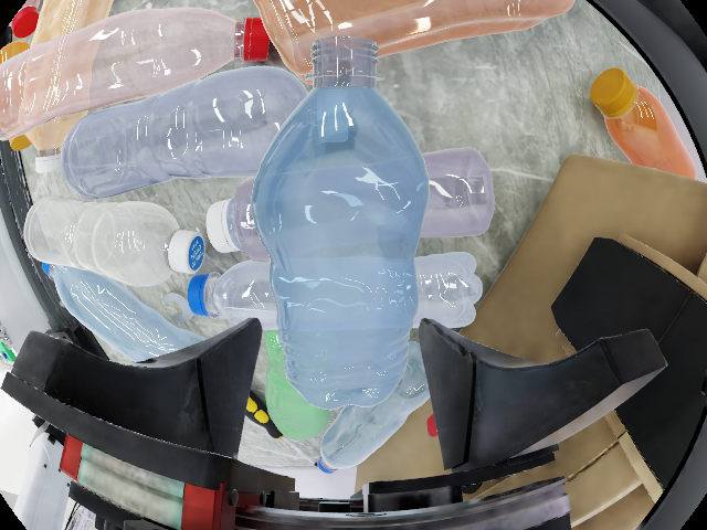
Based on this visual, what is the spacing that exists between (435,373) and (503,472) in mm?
63

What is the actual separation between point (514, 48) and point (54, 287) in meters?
0.557

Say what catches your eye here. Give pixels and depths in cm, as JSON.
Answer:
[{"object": "small orange plastic bottle", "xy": [644, 142], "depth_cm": 12.0}, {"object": "blue plastic bottle", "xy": [319, 220], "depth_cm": 11.5}]

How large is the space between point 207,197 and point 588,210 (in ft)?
0.868

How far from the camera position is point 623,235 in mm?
91

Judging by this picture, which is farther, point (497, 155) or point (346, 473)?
point (346, 473)

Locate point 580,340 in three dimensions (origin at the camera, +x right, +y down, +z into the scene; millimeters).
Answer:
(96, 32, 94)

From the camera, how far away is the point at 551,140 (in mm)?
171

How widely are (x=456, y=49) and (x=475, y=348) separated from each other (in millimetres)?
185

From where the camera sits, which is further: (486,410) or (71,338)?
(71,338)

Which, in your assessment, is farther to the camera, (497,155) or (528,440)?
(497,155)

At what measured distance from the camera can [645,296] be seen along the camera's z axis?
2.66 inches

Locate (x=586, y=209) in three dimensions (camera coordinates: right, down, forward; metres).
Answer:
(0.146, -0.035, 0.138)

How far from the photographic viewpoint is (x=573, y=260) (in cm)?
13.9

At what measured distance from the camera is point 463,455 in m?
0.086

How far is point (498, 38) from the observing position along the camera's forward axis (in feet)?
0.463

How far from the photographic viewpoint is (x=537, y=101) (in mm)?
159

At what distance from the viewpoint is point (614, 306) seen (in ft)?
0.268
